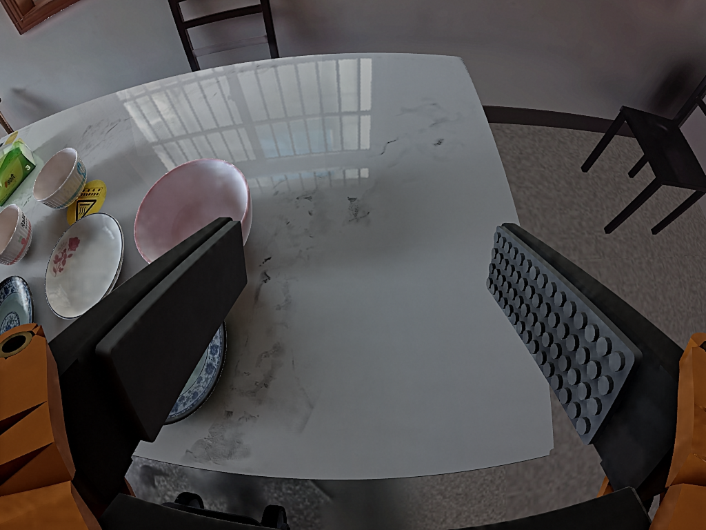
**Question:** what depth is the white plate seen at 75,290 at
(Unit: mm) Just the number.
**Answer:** 407

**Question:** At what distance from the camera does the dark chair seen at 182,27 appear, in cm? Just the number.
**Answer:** 89.6

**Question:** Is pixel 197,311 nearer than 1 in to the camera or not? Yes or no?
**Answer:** No.

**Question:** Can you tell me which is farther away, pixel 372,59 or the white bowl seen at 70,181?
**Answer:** pixel 372,59

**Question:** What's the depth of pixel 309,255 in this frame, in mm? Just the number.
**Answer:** 425

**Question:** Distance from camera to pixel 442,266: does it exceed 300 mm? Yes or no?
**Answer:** Yes.

